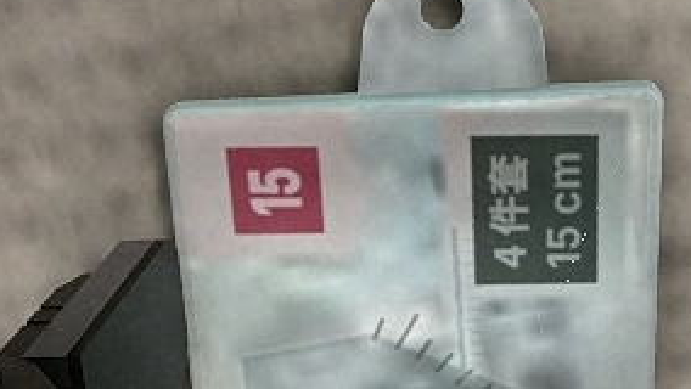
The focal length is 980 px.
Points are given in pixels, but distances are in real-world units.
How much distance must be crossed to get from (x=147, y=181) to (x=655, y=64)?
83 mm

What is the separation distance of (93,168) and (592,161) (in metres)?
0.079

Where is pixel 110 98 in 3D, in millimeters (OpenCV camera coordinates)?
(-36, -15, 160)

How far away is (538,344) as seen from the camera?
15.8cm

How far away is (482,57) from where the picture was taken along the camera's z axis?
14.6cm

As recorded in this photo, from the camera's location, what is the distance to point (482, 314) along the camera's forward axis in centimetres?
15.8

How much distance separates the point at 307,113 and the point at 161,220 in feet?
0.109

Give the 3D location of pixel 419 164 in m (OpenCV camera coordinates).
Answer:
(0.011, -0.005, 0.150)

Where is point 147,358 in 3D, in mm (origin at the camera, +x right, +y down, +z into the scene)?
(-26, 22, 138)

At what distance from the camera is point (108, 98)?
160 millimetres

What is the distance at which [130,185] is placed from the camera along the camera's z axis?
0.164 metres

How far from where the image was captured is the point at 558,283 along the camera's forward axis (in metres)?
0.154

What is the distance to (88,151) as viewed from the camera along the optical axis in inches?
6.42

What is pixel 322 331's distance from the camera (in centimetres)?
16.2

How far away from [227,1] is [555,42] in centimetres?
5.1

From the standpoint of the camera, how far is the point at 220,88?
15.7 cm
